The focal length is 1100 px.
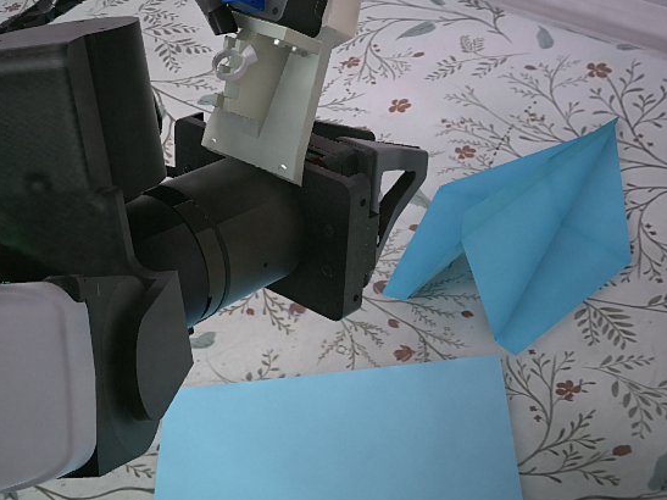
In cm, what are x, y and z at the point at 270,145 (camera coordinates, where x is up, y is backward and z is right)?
(4.2, -44.8, -2.6)

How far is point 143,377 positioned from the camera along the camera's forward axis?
1.090 feet

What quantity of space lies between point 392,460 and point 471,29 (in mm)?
402

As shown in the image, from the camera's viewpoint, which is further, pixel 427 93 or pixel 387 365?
pixel 427 93

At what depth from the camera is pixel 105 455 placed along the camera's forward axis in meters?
0.32

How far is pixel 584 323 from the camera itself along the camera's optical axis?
643 mm

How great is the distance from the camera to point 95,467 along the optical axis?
310 mm

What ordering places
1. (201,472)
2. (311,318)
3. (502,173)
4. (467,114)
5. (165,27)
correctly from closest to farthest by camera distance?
(201,472)
(311,318)
(502,173)
(467,114)
(165,27)

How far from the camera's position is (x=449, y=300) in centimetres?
67.1

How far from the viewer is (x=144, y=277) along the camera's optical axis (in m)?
0.37

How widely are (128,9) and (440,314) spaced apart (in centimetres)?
46.2

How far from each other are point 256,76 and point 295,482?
0.816 feet

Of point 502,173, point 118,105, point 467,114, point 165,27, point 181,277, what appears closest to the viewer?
point 118,105

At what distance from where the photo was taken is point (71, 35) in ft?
1.20

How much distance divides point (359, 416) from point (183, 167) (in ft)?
0.65

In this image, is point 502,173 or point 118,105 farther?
point 502,173

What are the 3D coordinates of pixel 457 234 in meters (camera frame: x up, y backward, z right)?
(0.010, -0.708, 0.080)

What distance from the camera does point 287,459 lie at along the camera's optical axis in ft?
1.98

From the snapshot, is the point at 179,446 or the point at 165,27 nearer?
the point at 179,446

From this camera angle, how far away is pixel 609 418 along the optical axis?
1.953 feet

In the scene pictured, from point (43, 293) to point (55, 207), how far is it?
3.09 inches

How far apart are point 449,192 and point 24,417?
1.611 feet

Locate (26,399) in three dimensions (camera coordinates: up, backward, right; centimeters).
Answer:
(-3.8, -27.8, -7.8)
